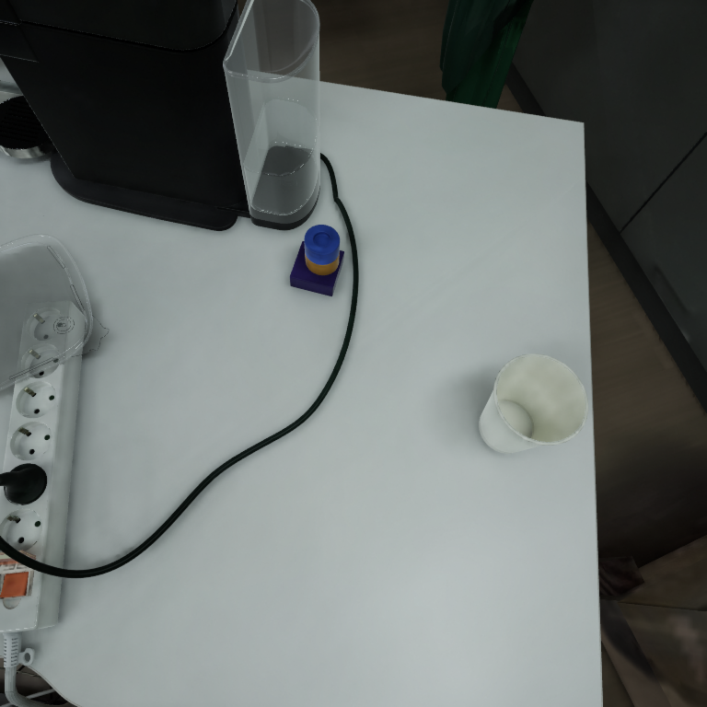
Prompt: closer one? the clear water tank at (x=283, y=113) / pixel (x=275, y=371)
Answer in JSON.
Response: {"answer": "clear water tank at (x=283, y=113)"}

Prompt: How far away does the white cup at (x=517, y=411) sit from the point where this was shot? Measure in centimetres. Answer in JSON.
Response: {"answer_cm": 60.4}

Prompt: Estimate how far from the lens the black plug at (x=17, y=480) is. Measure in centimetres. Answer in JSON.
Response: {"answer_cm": 47.9}

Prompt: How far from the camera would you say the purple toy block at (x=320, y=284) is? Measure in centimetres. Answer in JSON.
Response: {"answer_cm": 63.1}

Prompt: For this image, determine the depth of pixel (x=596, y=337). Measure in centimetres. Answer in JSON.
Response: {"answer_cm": 148.7}

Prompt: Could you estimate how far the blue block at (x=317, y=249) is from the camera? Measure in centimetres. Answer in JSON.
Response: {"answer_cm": 59.3}

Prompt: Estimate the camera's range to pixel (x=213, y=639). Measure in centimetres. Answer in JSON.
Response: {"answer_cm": 50.7}

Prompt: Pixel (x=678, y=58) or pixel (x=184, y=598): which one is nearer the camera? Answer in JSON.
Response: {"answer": "pixel (x=184, y=598)"}

